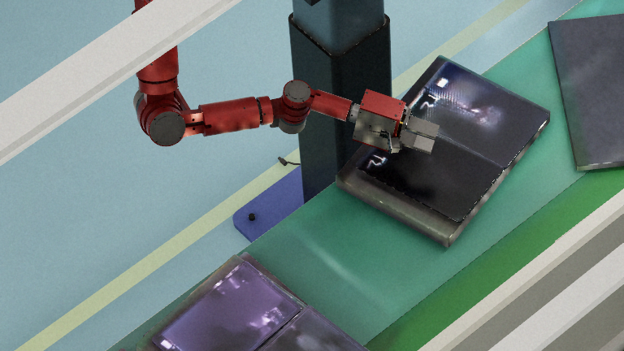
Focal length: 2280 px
> Tell me how far it is between the spot at (223, 125) and the spot at (236, 224). In feet, please.
3.3 ft
> I'd like the distance from the camera to the spot at (223, 125). In feet, please.
14.7 ft
> How far from the camera would you say the spot at (604, 49) is? In feet, please.
15.7 ft
> Between the spot at (112, 81) and the tablet at (463, 98), what's the distance? In feet, please.
4.8 ft
> Which of these two is further from the camera: the spot at (112, 81), the tablet at (463, 98)?
the tablet at (463, 98)
> Tell me by how much the spot at (236, 224) is farther from the camera than the spot at (79, 67). In feet, please.
6.9 ft
> what is distance between the spot at (79, 67) and the purple rectangular panel at (253, 316)
In feet, please.
3.6 ft
